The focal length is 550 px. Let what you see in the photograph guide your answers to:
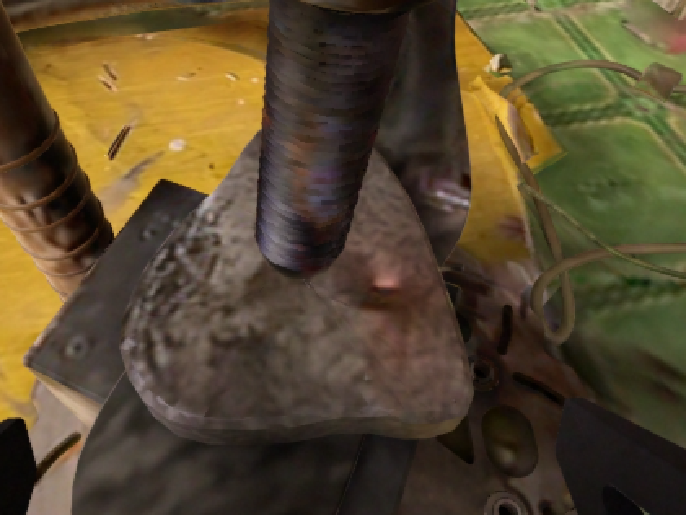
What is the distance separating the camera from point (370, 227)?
0.555 feet

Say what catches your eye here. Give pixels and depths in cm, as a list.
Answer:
- brown power cord (654, 83): 43.3 cm

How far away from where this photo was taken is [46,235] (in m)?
0.160

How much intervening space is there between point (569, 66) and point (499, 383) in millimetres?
282

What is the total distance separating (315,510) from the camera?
0.473 feet

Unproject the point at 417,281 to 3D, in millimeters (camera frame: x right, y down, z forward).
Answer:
(21, 6, 161)

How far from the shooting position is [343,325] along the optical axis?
152 mm

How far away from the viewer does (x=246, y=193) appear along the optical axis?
17.2cm

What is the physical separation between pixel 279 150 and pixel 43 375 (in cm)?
12.0

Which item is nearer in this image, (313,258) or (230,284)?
(313,258)

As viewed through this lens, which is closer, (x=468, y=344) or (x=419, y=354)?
(x=419, y=354)

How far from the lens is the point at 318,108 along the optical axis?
79 mm

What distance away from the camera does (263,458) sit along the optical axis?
0.149 meters

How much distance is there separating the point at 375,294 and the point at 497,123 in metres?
0.286

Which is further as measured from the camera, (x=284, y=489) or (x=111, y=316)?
(x=111, y=316)

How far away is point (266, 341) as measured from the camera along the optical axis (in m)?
0.148

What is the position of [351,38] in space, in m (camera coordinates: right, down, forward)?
(0.001, -0.028, 0.069)

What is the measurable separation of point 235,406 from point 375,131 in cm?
8.1
